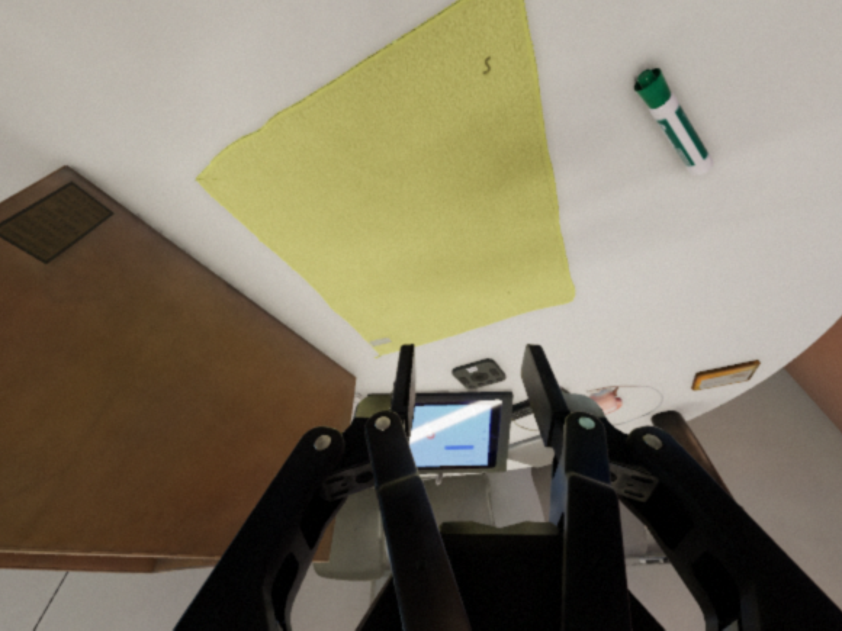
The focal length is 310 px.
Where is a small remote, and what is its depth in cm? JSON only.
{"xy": [471, 377], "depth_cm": 58.0}
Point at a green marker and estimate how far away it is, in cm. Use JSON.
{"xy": [672, 125], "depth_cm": 25.8}
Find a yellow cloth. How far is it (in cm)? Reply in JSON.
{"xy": [437, 158], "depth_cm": 28.8}
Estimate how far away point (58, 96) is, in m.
0.248
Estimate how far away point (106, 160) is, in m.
0.285
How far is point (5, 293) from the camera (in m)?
0.228
